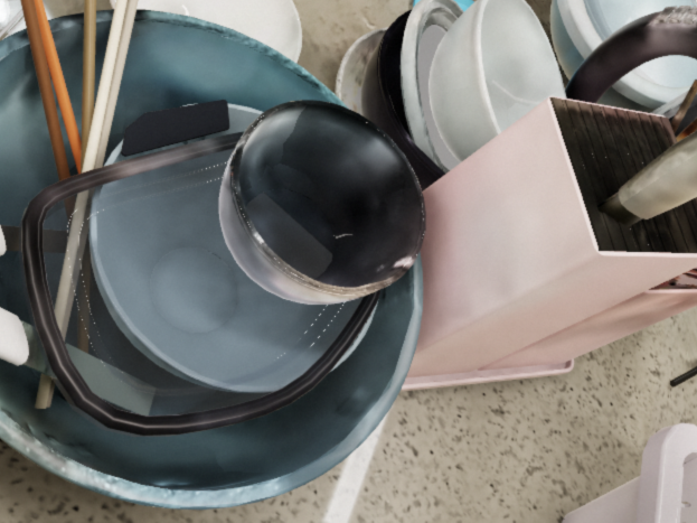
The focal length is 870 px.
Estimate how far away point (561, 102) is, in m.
0.446
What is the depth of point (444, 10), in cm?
64.5
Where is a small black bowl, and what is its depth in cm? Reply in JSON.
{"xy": [379, 239], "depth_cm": 49.0}
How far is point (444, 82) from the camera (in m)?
0.588
